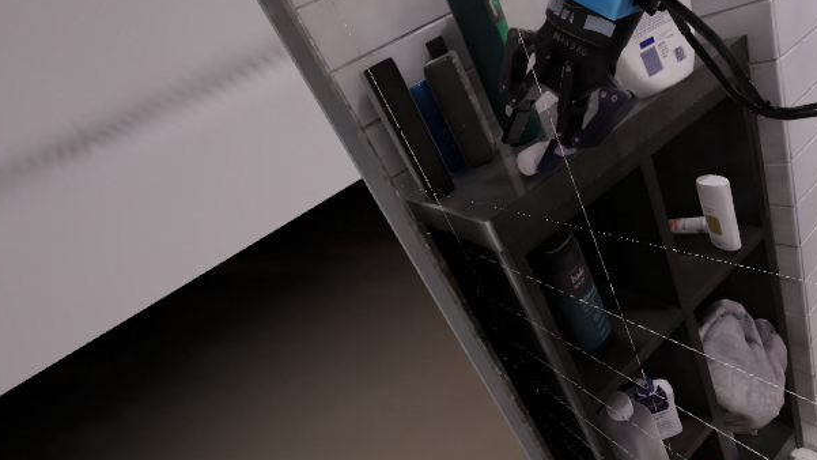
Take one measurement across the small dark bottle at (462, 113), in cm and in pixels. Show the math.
Physical size: about 16.8 cm
Edges: (430, 41), (485, 164)
Apparent size = sqrt((485 - 430)^2 + (164 - 41)^2) = 135 px
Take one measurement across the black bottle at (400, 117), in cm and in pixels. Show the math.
Physical size: about 14.3 cm
Edges: (374, 64), (433, 182)
Apparent size = sqrt((433 - 374)^2 + (182 - 64)^2) = 132 px
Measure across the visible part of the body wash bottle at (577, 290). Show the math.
Physical size: about 6.5 cm
Edges: (548, 303), (594, 283)
Apparent size = sqrt((594 - 548)^2 + (303 - 283)^2) = 50 px
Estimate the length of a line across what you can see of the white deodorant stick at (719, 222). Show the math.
Physical size: about 11.8 cm
Edges: (711, 175), (725, 250)
Apparent size = sqrt((725 - 711)^2 + (250 - 175)^2) = 76 px
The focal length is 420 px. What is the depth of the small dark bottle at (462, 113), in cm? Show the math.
Distance = focal length * physical size / apparent size = 420 * 16.8 / 135 = 52.3 cm
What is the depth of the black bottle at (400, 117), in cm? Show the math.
Distance = focal length * physical size / apparent size = 420 * 14.3 / 132 = 45.5 cm
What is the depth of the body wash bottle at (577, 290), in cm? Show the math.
Distance = focal length * physical size / apparent size = 420 * 6.5 / 50 = 54.6 cm
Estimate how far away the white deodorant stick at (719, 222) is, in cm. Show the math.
Distance = focal length * physical size / apparent size = 420 * 11.8 / 76 = 65.2 cm
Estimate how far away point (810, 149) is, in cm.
61.8
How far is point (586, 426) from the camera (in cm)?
52.4
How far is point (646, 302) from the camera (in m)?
0.621
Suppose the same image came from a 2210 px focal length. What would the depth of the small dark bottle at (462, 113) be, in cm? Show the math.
Distance = focal length * physical size / apparent size = 2210 * 16.8 / 135 = 275.0 cm
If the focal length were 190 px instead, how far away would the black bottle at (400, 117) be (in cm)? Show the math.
Distance = focal length * physical size / apparent size = 190 * 14.3 / 132 = 20.6 cm
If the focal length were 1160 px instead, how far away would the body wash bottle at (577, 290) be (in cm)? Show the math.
Distance = focal length * physical size / apparent size = 1160 * 6.5 / 50 = 150.8 cm
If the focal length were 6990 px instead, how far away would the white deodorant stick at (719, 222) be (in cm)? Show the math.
Distance = focal length * physical size / apparent size = 6990 * 11.8 / 76 = 1085.3 cm
